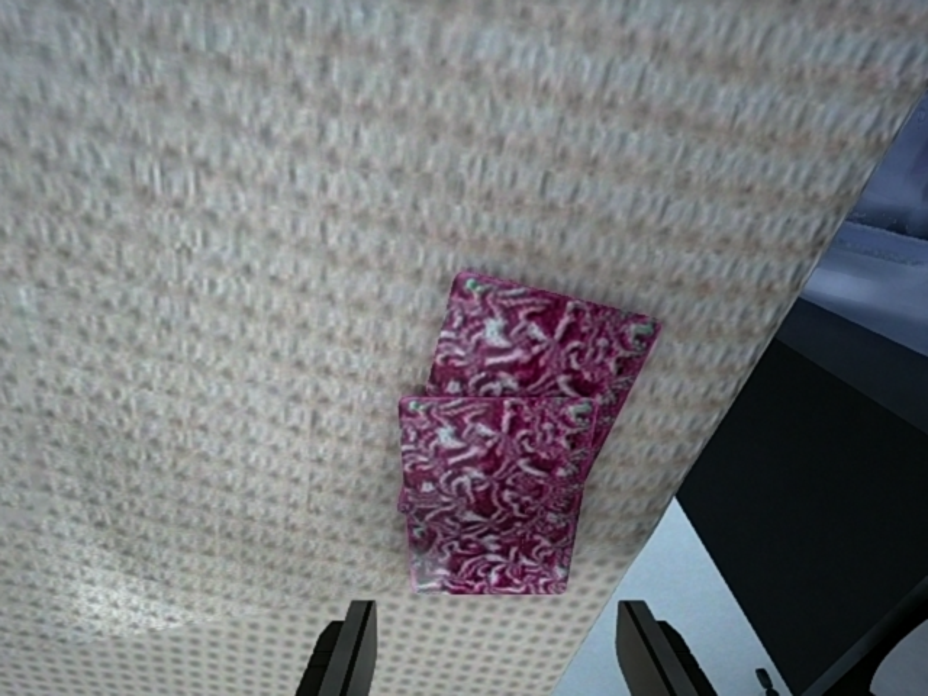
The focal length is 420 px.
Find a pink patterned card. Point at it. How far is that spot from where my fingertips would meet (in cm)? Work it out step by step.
Where the fingertips would meet: pixel (496, 619), depth ≈ 13.3 cm
Pink patterned card: pixel (512, 518), depth ≈ 14.0 cm
Forward = object depth - fingertip depth = 14.0 - 13.3 = 0.7 cm
Right of the fingertips ≈ 0.6 cm
Down from the fingertips ≈ -2.9 cm
Distance = √(forward² + right² + down²) = √(0.7² + 0.6² + (-2.9)²) = 3.0 cm
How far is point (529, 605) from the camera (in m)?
0.170
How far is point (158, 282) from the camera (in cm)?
11.0
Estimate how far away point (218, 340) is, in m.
0.118
